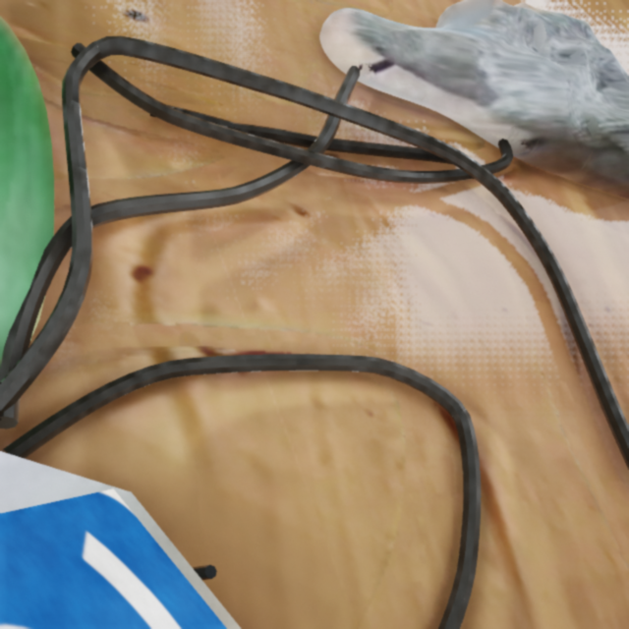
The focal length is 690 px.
Range to the black cords at pixel column 75, row 284? Measure in mm.
225

Estimate the real-world distance between the black cords at pixel column 75, row 284 and the grey rag at pixel column 523, row 64. Measure in mm.
293

Estimate depth: the spot at pixel column 391, row 26. Measure in mm.
409

